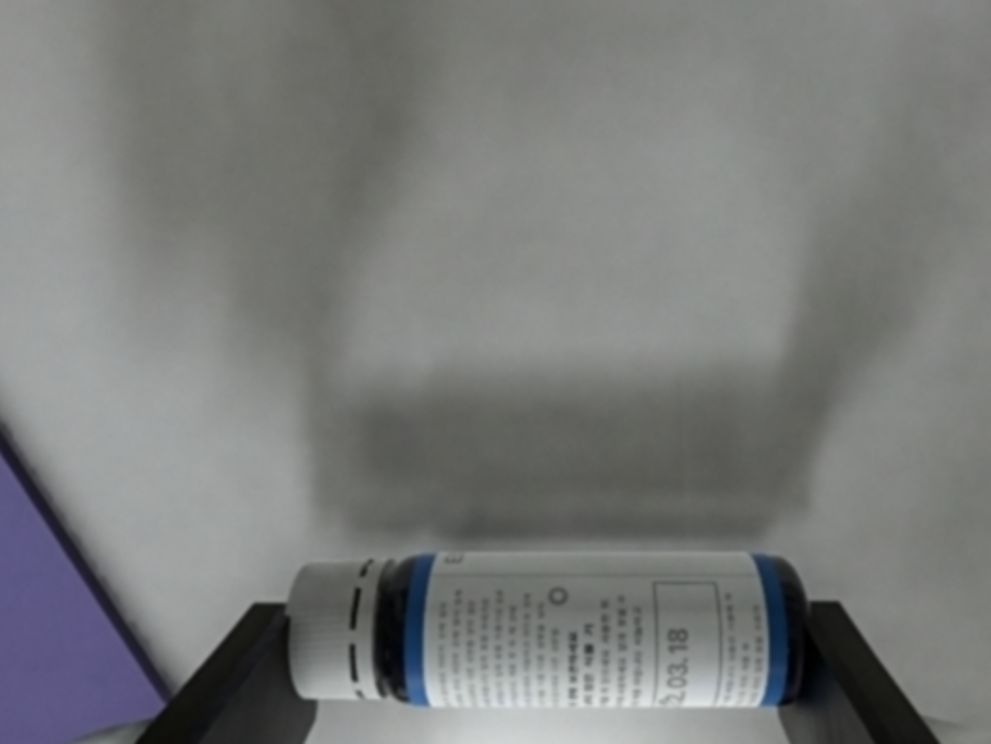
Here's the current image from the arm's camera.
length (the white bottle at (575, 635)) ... 6.2 cm
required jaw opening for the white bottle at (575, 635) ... 2.3 cm
